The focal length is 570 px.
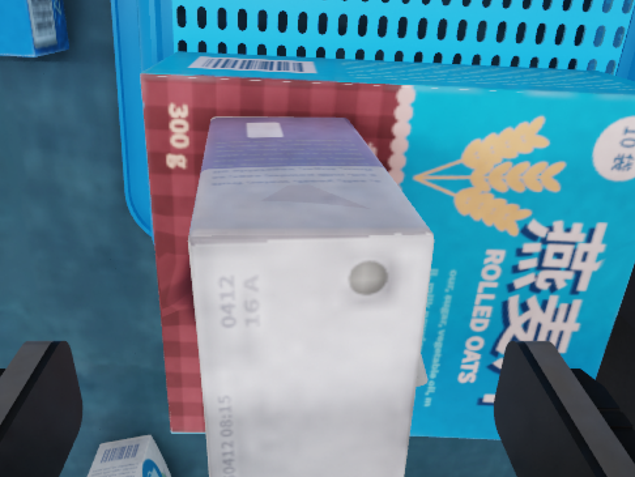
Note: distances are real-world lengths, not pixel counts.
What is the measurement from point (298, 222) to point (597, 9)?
0.604 feet

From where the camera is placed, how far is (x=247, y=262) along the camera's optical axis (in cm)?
9.1

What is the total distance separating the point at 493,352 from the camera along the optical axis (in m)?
0.211

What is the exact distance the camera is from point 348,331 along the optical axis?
99 millimetres

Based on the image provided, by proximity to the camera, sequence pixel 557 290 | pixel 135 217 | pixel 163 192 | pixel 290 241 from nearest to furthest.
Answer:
pixel 290 241, pixel 163 192, pixel 557 290, pixel 135 217

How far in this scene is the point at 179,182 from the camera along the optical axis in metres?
0.177

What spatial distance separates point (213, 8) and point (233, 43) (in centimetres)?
1.4

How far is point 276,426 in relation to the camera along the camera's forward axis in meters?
0.105

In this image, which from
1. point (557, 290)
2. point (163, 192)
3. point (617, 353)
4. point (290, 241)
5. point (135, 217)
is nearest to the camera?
point (290, 241)

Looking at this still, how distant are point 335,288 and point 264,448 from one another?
3.7 centimetres

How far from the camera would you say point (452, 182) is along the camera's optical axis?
18.2 centimetres

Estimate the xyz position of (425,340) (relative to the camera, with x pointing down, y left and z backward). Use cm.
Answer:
(3.7, -3.9, -20.7)

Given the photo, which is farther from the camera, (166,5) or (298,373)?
(166,5)

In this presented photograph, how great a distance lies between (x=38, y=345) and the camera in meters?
0.101

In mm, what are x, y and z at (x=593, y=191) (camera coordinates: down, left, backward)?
(-15, -88, -186)

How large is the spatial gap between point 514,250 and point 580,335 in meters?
0.045

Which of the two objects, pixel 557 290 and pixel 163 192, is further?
pixel 557 290

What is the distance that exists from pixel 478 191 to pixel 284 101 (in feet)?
0.224

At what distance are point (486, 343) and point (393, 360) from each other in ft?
0.383

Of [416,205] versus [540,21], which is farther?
[540,21]

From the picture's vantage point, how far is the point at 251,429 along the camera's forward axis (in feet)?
0.344

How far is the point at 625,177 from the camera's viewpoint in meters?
0.184

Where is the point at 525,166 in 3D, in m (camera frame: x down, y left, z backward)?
(-0.022, -0.065, -0.181)
